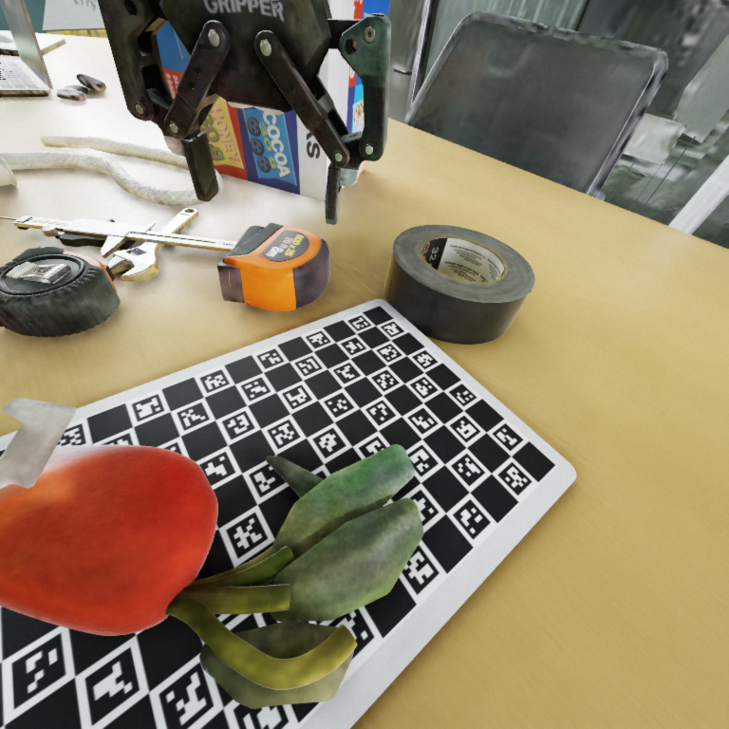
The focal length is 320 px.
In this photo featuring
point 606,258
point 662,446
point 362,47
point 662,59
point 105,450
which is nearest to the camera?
point 105,450

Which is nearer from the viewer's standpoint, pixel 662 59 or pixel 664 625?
pixel 664 625

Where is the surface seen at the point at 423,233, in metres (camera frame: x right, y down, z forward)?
(0.057, -0.125, 0.306)

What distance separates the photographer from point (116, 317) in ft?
0.827

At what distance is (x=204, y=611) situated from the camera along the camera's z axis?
106 mm

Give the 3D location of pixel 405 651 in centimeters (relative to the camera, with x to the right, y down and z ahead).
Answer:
(1.7, 12.0, 13.4)

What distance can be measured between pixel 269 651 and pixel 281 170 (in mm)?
483

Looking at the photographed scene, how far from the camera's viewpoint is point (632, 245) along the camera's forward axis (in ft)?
1.501

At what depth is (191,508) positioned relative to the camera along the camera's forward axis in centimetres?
11.4

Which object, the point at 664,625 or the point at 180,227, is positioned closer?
the point at 664,625

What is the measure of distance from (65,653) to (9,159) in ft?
1.800

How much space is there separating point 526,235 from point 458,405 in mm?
336

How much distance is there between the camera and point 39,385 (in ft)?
0.672

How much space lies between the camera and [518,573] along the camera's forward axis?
16.4cm

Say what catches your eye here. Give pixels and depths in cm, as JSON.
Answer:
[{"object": "orange measuring tape", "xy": [275, 280], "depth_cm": 24.2}, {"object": "open laptop", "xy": [12, 84], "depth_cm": 60.9}, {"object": "silver wrench", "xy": [126, 259], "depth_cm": 28.6}, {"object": "silver caliper", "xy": [117, 234], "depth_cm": 30.5}, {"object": "radish", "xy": [85, 505], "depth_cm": 9.5}, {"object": "dark tape roll", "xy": [464, 271], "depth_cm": 33.0}]

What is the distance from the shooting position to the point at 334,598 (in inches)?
4.90

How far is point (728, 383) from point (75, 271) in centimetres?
53.6

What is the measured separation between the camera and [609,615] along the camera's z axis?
6.16 inches
